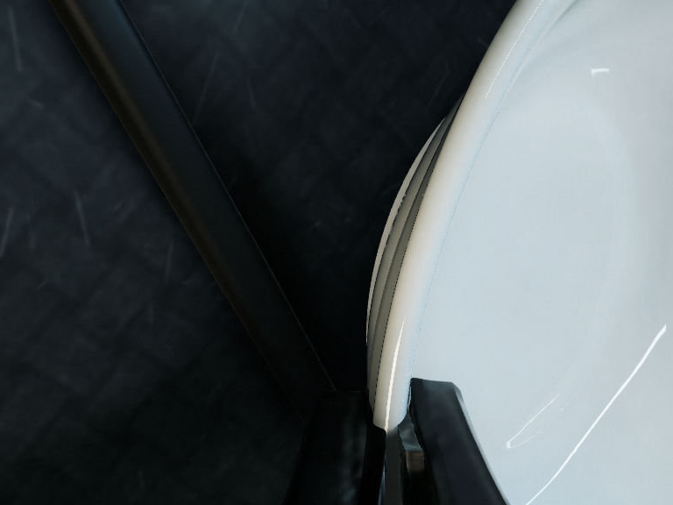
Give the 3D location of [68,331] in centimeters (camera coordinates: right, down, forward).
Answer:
(-3.7, 1.1, 13.4)

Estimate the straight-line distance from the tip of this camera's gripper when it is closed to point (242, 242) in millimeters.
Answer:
36

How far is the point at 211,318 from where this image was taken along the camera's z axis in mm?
147

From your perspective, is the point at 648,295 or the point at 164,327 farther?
the point at 648,295

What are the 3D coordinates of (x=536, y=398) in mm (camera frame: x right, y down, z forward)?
(37, 27, 177)

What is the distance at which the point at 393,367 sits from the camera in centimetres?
10.6

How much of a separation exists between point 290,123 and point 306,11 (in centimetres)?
1.7

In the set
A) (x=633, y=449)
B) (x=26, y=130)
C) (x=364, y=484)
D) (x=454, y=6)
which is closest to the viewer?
(x=364, y=484)

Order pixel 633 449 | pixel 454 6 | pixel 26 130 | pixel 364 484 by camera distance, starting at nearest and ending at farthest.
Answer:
pixel 364 484 → pixel 26 130 → pixel 454 6 → pixel 633 449

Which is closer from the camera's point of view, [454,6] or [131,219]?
[131,219]

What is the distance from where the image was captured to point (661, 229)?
0.191 metres

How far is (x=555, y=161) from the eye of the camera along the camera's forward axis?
0.163 meters

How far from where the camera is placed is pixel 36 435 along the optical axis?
0.136 metres

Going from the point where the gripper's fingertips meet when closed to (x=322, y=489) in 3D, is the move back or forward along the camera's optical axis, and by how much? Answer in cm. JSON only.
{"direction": "back", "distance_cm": 2.1}

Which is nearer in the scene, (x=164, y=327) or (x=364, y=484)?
(x=364, y=484)

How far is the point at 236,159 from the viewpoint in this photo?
0.142 m

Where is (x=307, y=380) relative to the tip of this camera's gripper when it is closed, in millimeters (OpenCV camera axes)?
(-12, -2, 31)

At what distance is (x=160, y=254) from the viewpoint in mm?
139

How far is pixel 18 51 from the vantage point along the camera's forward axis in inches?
4.75

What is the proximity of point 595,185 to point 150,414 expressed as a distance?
8.9 cm

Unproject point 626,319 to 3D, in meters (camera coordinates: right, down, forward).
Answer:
(0.059, 0.014, 0.193)

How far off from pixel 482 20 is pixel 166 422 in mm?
85

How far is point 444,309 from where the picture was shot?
0.151 meters

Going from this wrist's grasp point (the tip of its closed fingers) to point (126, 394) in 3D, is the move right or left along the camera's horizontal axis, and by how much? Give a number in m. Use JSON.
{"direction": "left", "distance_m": 0.038}

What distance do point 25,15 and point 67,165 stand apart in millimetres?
20

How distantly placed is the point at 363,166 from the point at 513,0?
41 millimetres
